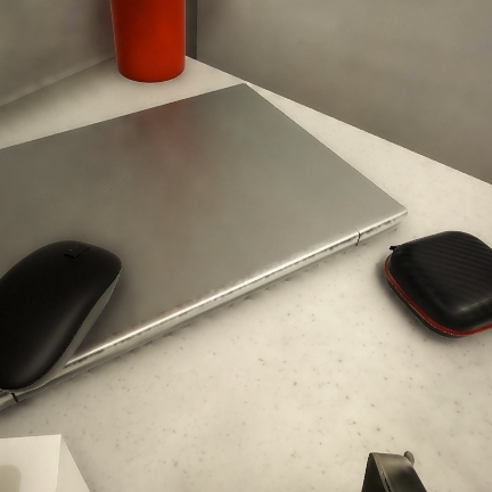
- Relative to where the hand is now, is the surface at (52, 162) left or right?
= left
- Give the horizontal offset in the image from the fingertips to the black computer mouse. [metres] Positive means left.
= 0.071
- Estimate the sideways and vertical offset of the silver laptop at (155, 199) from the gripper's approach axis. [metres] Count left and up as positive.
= (0.022, -0.031)
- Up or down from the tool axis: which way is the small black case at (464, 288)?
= down
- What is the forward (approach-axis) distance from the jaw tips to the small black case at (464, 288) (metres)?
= 0.196
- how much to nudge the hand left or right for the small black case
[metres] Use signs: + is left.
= -0.177
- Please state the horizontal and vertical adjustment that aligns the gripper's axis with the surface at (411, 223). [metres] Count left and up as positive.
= (-0.184, -0.054)
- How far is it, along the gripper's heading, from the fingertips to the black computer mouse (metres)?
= 0.151
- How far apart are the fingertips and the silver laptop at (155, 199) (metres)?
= 0.288
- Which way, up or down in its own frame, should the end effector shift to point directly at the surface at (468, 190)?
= down
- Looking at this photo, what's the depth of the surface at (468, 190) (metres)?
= 0.413
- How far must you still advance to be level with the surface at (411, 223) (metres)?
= 0.293
